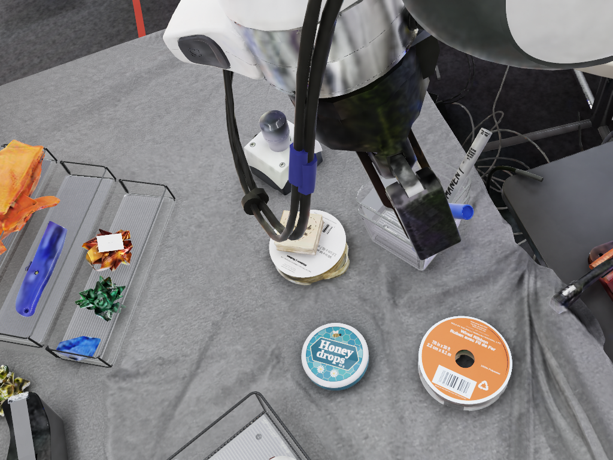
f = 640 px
Operator: What distance separates the orange ribbon spool at (445, 348) from the camera? In millimeters, please.
Robot: roughly 707 mm
Operator: Is the white marker at (464, 173) in excess of 300 mm from the lens?
Robot: yes
Operator: I want to know how far the clear box at (406, 254) is from the camera. In millimeters, please.
Robot: roughly 767 mm
